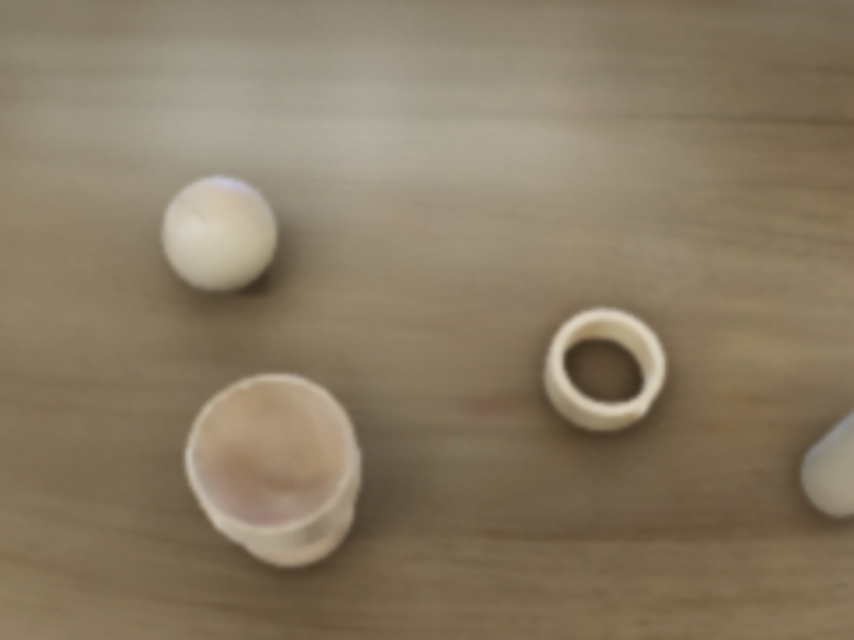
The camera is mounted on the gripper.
Could you figure out which of the wooden ring and the wooden goblet at <260, 498> is farther away?
Answer:
the wooden ring
The wooden sphere less wide than 5 cm?
Answer:
yep
